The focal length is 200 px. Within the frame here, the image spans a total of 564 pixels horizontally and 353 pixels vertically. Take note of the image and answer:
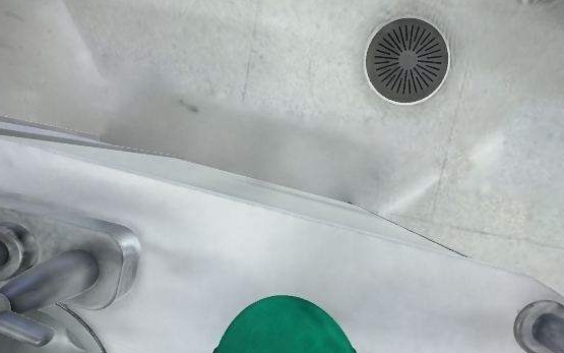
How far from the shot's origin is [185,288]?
15.3 cm

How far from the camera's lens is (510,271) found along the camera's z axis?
5.82 inches

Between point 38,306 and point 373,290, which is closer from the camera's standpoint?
point 38,306

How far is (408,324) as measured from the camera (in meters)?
0.149

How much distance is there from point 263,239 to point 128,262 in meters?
0.096

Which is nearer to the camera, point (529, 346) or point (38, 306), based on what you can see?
point (38, 306)

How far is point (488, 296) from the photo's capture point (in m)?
0.147

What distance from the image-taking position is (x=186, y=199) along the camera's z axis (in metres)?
0.152

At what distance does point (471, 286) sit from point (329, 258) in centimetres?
10.8

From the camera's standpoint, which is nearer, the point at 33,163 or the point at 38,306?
the point at 38,306

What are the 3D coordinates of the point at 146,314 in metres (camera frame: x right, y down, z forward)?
(-0.104, 0.108, 0.154)

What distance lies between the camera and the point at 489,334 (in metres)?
0.147

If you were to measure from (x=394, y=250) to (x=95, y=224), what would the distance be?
21.8cm

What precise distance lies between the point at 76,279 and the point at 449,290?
0.834 feet

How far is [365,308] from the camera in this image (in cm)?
15.0

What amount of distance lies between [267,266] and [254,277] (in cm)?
1.3

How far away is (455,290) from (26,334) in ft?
0.833

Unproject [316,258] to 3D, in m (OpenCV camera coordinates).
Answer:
(0.026, 0.063, 0.150)

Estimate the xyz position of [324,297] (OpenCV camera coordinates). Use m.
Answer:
(0.032, 0.093, 0.150)

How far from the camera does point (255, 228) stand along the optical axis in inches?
5.95

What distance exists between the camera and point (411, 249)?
14.8cm
